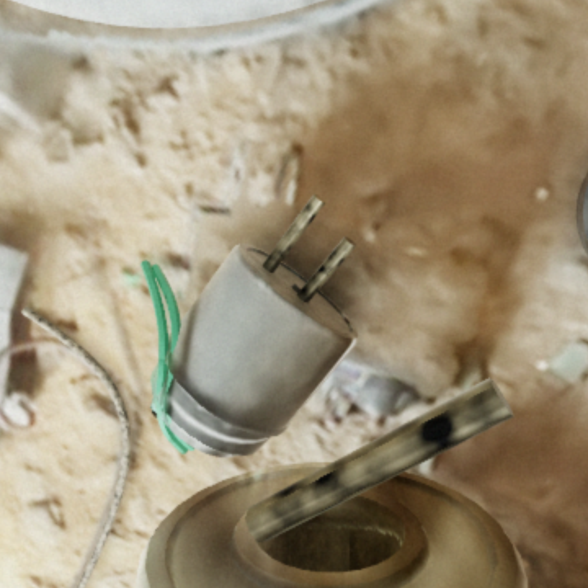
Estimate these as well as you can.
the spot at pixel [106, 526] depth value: 26.6 centimeters
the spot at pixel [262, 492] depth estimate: 9.6 centimeters
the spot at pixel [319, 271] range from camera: 19.4 centimeters
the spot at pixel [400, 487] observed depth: 9.6 centimeters
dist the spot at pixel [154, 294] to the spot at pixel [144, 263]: 1.9 centimeters
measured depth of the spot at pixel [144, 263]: 22.4 centimeters
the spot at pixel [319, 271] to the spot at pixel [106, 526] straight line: 18.1 centimeters
